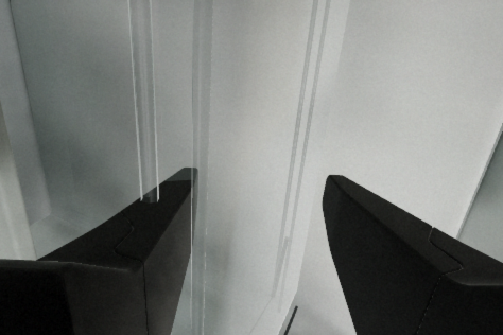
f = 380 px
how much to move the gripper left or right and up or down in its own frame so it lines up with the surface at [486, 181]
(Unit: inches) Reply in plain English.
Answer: To center the surface at [486, 181] on the tool axis, the gripper moves 5.5 inches to the right and 2.1 inches down.
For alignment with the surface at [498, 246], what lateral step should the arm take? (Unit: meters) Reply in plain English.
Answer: Lining my fingers up with the surface at [498, 246] takes a sideways move of 0.155 meters to the right.
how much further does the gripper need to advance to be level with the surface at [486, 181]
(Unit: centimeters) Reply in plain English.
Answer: Along the gripper's pointing direction, the surface at [486, 181] lies ahead of the fingertips by 10.0 centimeters.
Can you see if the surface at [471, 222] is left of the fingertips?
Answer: No.
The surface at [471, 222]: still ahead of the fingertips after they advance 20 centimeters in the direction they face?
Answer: No.
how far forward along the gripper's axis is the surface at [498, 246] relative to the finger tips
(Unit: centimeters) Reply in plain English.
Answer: For the fingertips to be even with the surface at [498, 246], the arm must advance 9.1 centimeters.
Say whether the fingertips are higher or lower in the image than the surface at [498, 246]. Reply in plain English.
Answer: The fingertips are higher in the image.
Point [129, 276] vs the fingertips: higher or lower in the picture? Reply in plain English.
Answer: In the picture, point [129, 276] appears lower than the fingertips.
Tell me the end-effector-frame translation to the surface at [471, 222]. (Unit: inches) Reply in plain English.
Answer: In the gripper's own frame, the offset from the fingertips to the surface at [471, 222] is 5.5 inches to the right, 3.3 inches down and 3.9 inches forward.
